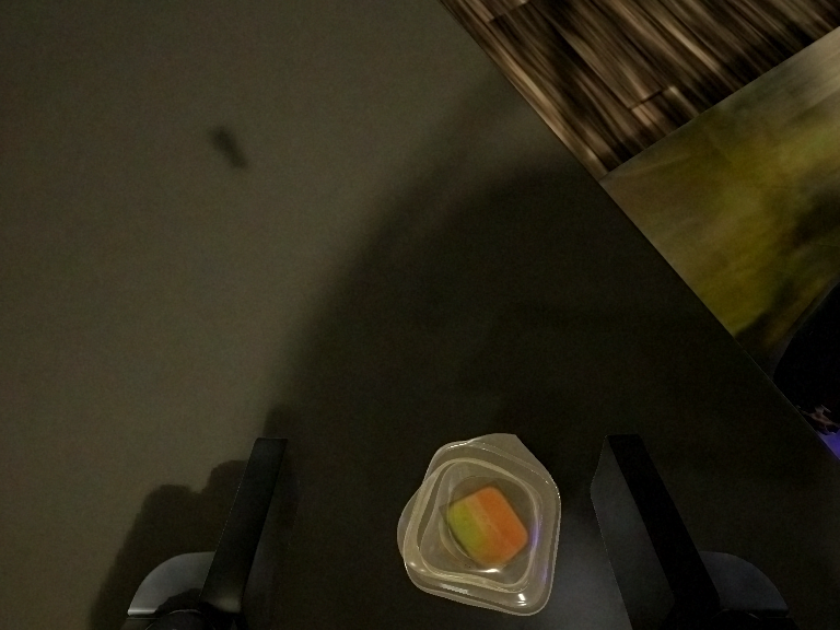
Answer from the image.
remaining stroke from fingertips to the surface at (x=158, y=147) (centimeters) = 11.7
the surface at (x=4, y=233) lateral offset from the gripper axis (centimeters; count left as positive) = 16.6
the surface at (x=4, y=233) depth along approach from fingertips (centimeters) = 8.9
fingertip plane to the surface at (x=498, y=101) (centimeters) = 12.7
